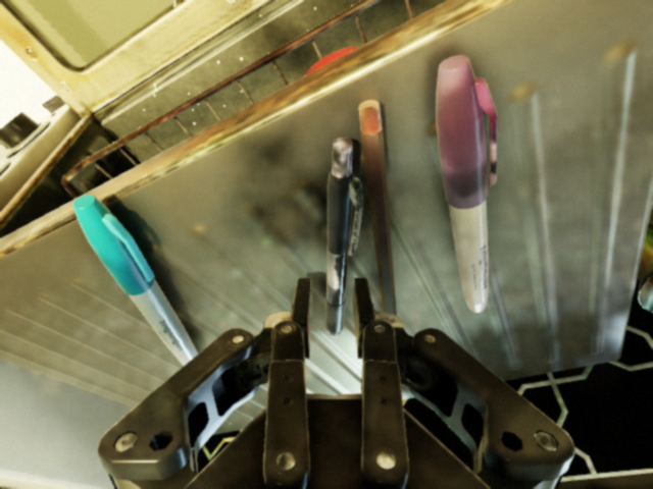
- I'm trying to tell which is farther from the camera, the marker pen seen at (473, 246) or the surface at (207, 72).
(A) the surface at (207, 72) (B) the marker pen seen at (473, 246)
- (A)
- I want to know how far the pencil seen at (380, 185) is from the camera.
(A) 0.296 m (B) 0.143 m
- (B)
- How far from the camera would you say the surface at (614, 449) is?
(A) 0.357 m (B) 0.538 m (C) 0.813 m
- (A)
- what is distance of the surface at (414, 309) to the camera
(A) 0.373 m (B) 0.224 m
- (B)
